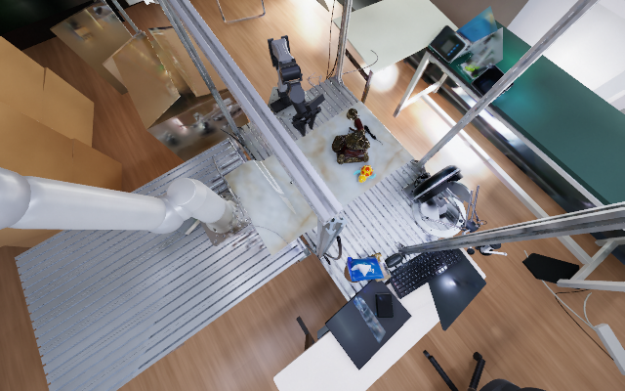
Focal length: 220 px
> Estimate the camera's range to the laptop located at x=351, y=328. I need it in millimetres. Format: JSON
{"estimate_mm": 1016}
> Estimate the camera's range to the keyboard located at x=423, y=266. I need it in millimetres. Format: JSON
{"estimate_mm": 1102}
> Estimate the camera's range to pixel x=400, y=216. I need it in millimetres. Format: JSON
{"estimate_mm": 1210}
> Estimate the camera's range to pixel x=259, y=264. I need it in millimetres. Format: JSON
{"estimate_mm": 1060}
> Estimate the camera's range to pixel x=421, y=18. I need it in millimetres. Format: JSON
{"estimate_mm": 1711}
